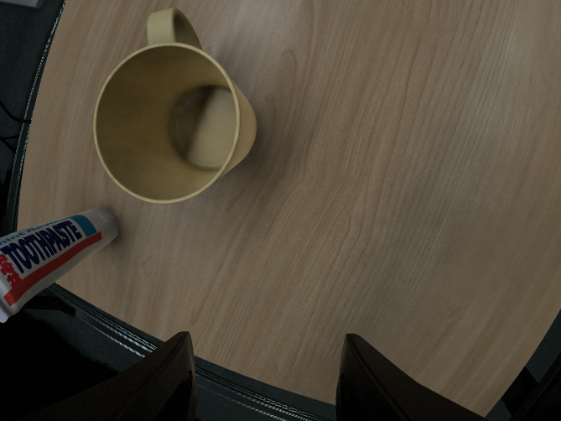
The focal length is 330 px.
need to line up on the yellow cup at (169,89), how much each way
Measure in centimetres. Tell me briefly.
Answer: I'd say 7 centimetres to the left and 8 centimetres up.
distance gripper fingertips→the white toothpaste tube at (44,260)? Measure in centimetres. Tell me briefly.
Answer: About 18 centimetres from the white toothpaste tube at (44,260).
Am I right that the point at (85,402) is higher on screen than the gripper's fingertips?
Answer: No.
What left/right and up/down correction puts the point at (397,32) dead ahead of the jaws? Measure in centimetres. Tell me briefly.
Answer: Jog 10 centimetres to the right and 13 centimetres up.
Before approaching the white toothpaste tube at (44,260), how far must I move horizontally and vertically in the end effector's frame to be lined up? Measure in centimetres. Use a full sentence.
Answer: Move the gripper 15 centimetres to the left and 3 centimetres down.
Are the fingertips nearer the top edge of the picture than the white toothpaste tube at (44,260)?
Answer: No.
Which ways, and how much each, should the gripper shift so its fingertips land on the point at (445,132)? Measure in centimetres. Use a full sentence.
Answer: Travel 14 centimetres to the right, 5 centimetres up and 17 centimetres forward.
